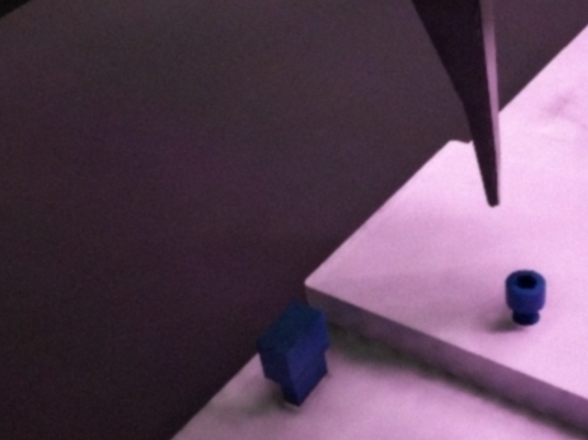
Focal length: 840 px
The blue block near (280,343) is at a depth of 0.26 m.
The estimated depth of the small blue fastener near (523,304) from the camera is 0.26 m.
Relative to the camera, point (189,47) sits at a depth of 0.53 m.
The distance from the camera to point (99,339) is 0.32 m.
The picture puts point (404,0) at a depth of 0.54 m.
Point (532,186) appears at a camera distance of 0.32 m.
